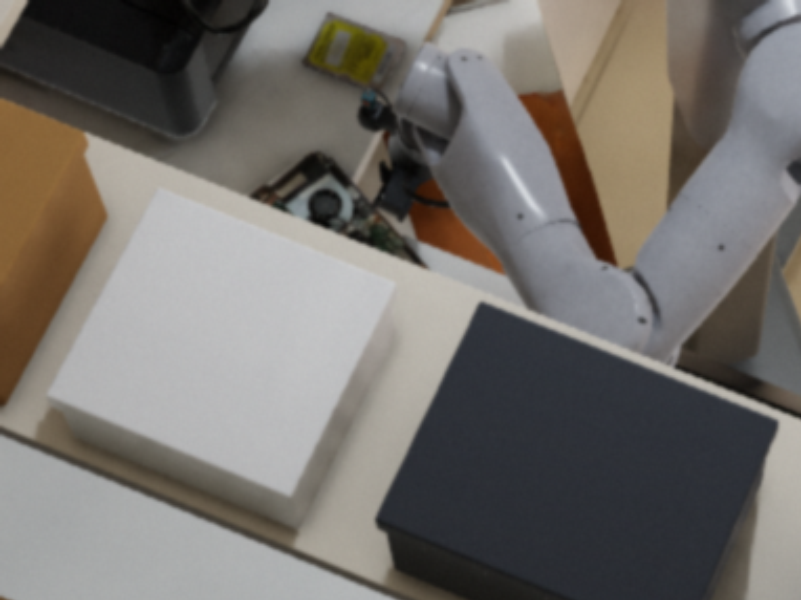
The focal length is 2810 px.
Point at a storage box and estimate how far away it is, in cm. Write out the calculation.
Pixel: (498, 477)
Endpoints: (419, 425), (729, 554)
Size in pixels = √((729 - 419)² + (554 - 425)²) = 336 px
Real size ≈ 25.2 cm
Depth = focal length × real size / size in pixels = 2810 × 25.2 / 336 = 210.8 cm
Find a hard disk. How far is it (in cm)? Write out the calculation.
Pixel: (344, 51)
Endpoints: (314, 37), (394, 68)
Size in pixels = √((394 - 314)² + (68 - 37)²) = 86 px
Real size ≈ 9.7 cm
Depth = focal length × real size / size in pixels = 2810 × 9.7 / 86 = 316.9 cm
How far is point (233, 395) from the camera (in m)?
2.153
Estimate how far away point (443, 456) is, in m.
2.103
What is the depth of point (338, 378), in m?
2.160
